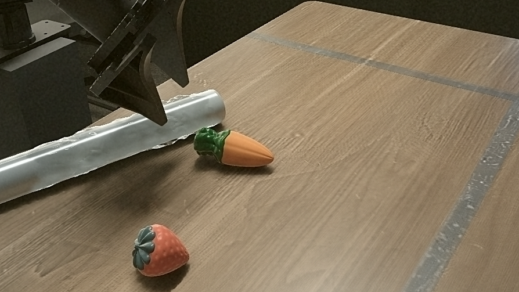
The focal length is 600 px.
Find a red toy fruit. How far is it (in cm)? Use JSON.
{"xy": [149, 249], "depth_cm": 51.7}
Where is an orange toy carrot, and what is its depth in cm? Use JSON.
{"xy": [227, 143], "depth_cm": 66.6}
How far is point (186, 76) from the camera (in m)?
0.677
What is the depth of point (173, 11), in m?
0.617
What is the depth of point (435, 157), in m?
0.696
